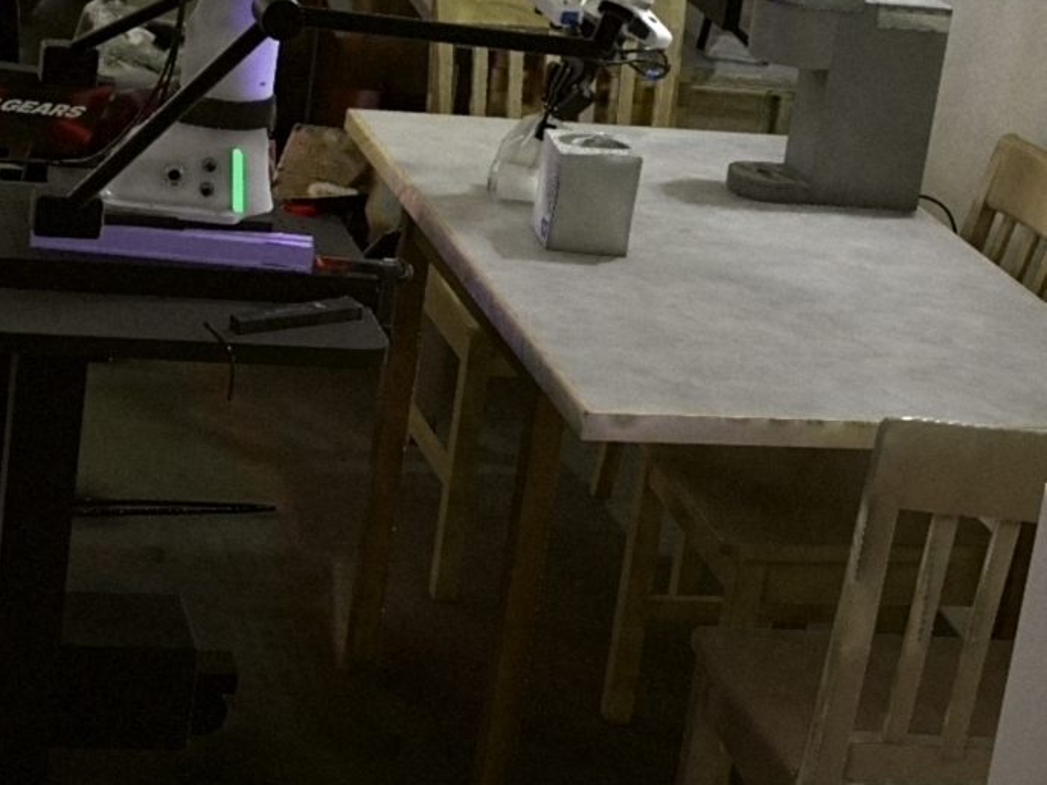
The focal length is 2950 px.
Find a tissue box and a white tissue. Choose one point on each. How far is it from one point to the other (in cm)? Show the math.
Tissue box: at (585, 205), depth ≈ 368.6 cm
White tissue: at (514, 157), depth ≈ 391.4 cm
Offset in the image plane ≈ 10.6 cm
Depth offset = 391.4 − 368.6 = 22.8 cm
Distance = √(offset in the image plane² + depth offset²) = √(10.6² + 22.8²) = 25.1 cm
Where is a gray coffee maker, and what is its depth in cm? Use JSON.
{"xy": [896, 52], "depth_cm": 403.1}
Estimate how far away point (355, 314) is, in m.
3.44
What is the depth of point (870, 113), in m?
4.05
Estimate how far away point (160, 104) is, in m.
3.50
